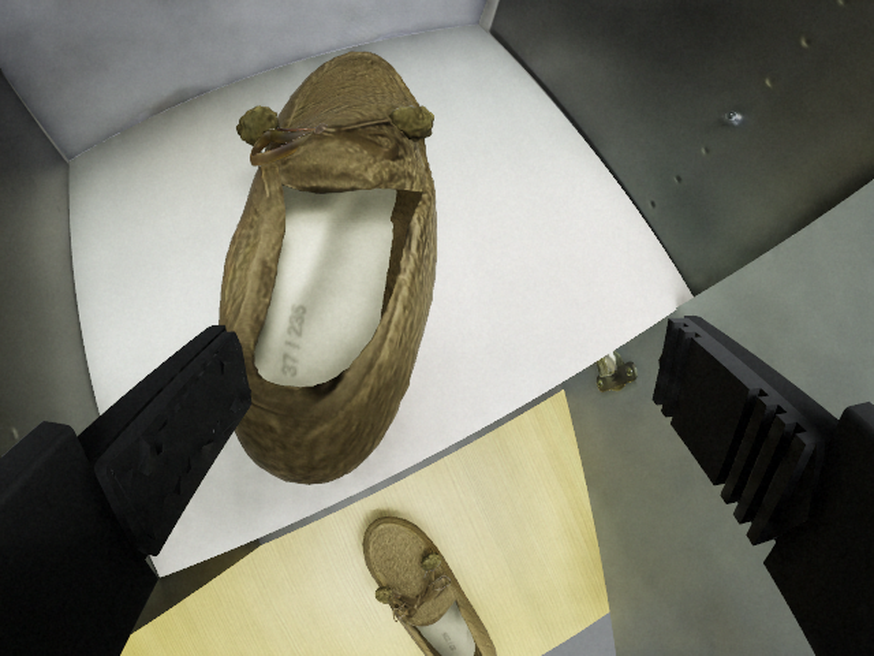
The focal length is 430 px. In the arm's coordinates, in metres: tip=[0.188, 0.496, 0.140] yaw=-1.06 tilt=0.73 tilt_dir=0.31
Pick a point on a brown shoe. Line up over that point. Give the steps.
Brown shoe: at (350, 131)
Spot straight below the gripper: (398, 433)
Gap right in the image: about -0.028 m
Gap up in the image: about 0.113 m
Image right, in the arm's axes = (cos(yaw), sin(yaw)) = (cos(-1.06), sin(-1.06)) = (0.489, -0.872)
Image up, in the arm's axes = (-sin(yaw), cos(yaw)) = (0.872, 0.489)
Move = gap right * image right + gap up * image up = -0.028 * (0.489, -0.872) + 0.113 * (0.872, 0.489) = (0.085, 0.080) m
New position = tip + move = (0.188, 0.496) + (0.085, 0.080) = (0.273, 0.576) m
Distance to move = sqrt(0.085^2 + 0.080^2) = 0.117 m
Already lined up (within 0.02 m)? 0.117 >= 0.02, so no
